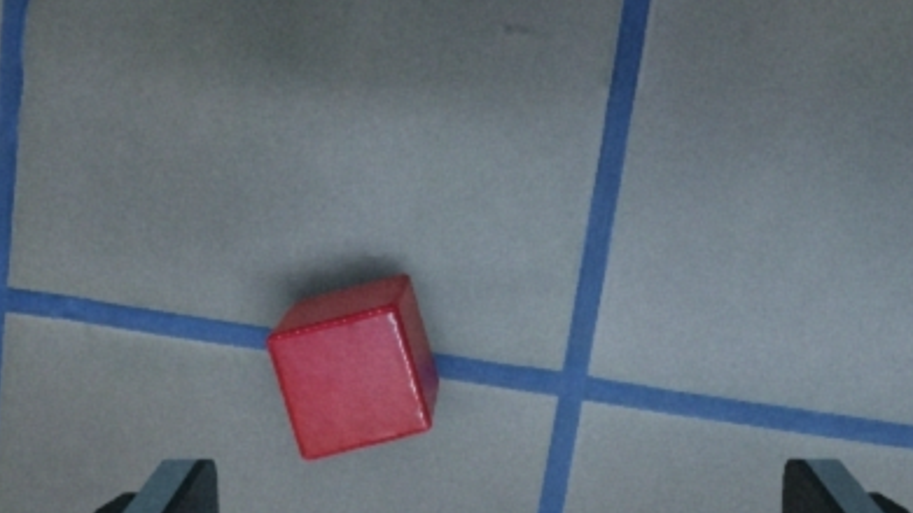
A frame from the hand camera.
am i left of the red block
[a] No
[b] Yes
[a] No
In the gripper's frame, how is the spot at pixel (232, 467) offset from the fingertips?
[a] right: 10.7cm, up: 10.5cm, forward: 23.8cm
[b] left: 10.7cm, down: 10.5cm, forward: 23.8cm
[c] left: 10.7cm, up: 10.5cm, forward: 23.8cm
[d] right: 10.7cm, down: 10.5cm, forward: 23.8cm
[b] left: 10.7cm, down: 10.5cm, forward: 23.8cm
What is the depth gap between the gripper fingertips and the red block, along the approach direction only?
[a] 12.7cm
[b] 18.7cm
[b] 18.7cm
